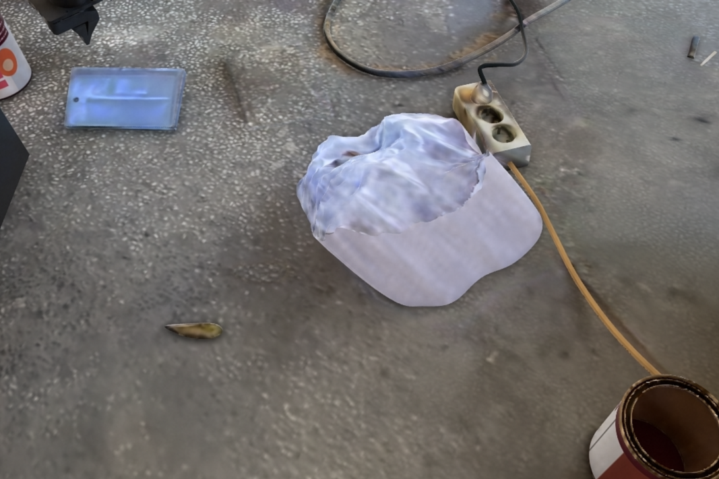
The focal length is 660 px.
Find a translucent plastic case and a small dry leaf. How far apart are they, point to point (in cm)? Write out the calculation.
Translucent plastic case: pixel (133, 95), depth: about 105.2 cm
Small dry leaf: pixel (186, 332), depth: about 84.0 cm
Gap across the image: about 37.7 cm
Depth gap = 105.2 - 84.0 = 21.2 cm
Distance = sqrt(gap across the image^2 + depth gap^2) = sqrt(37.7^2 + 21.2^2) = 43.3 cm
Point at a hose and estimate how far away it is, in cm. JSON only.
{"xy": [417, 73], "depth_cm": 110.2}
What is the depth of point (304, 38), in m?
1.169
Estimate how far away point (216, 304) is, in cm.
86.9
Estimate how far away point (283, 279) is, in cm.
88.9
